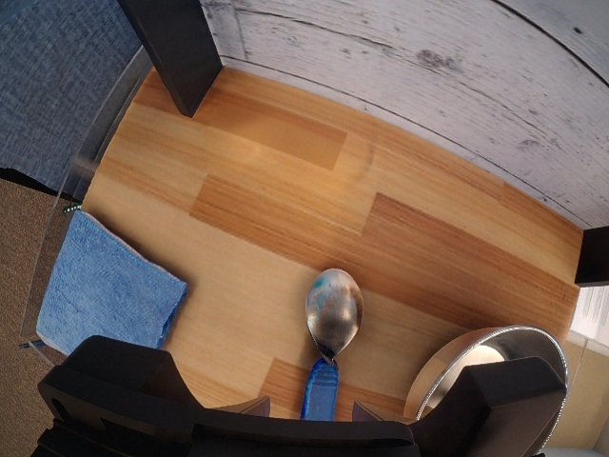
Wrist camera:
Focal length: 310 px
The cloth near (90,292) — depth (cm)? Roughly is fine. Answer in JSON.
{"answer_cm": 16}
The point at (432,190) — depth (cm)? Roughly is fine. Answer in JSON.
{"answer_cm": 19}
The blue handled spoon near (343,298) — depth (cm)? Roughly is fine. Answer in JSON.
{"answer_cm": 16}
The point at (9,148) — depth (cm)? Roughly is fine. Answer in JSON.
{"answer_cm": 13}
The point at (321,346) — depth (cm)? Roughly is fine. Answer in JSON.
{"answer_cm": 16}
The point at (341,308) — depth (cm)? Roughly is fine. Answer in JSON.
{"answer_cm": 16}
